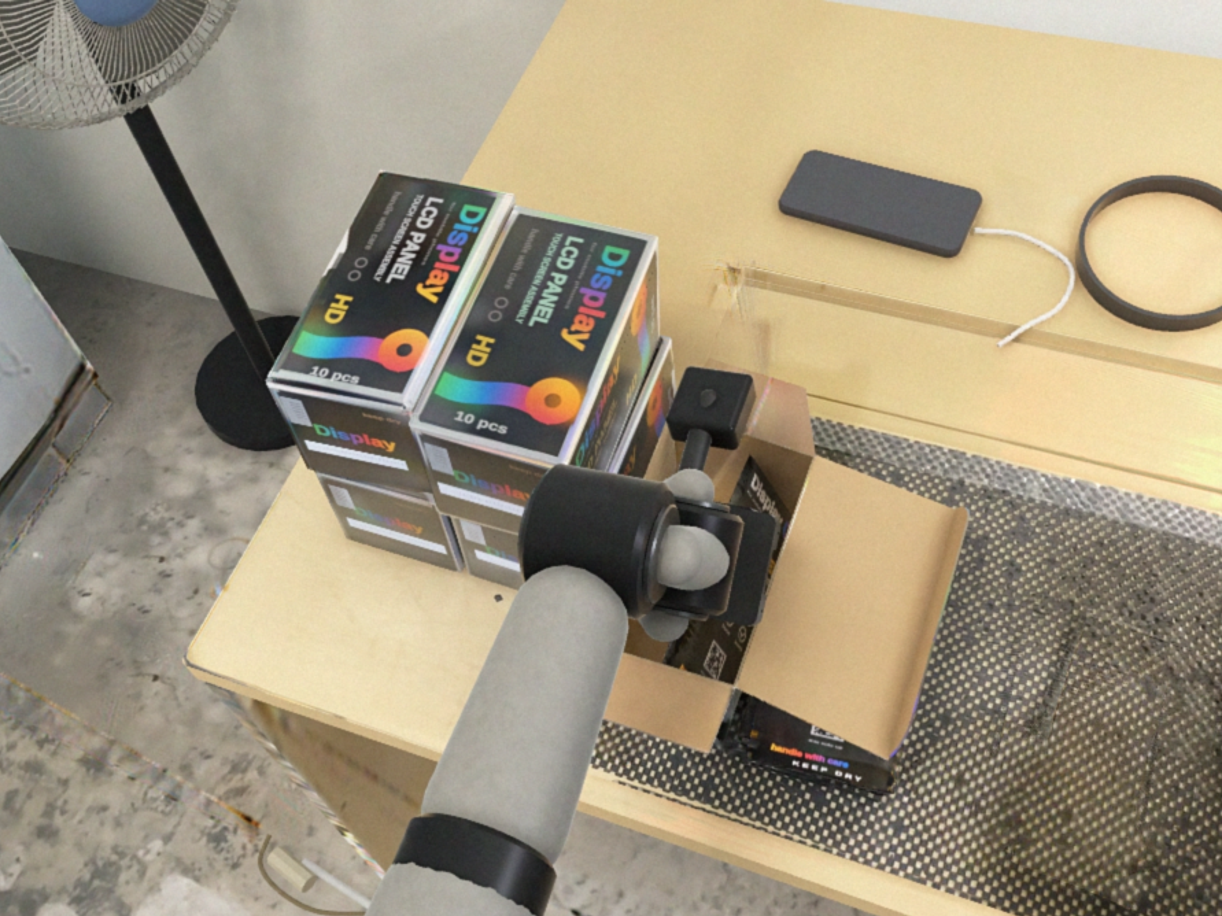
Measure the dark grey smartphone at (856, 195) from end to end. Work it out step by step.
Real size ≈ 15.7 cm
Edges: (790, 178), (972, 227)
Size in the image = sqrt((972 - 790)^2 + (227 - 178)^2) = 188 px
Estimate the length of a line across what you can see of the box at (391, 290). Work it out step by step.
Real size ≈ 20.9 cm
Edges: (337, 475), (424, 178)
Size in the image = sqrt((424 - 337)^2 + (475 - 178)^2) = 309 px
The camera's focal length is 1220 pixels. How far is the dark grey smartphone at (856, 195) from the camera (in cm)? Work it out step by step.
Depth = focal length * real size / size in the image = 1220 * 15.7 / 188 = 101.9 cm
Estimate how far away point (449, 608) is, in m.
0.886
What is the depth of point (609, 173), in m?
1.093
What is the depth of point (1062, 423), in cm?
91.0
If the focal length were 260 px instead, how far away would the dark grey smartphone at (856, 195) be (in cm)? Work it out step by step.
Depth = focal length * real size / size in the image = 260 * 15.7 / 188 = 21.7 cm
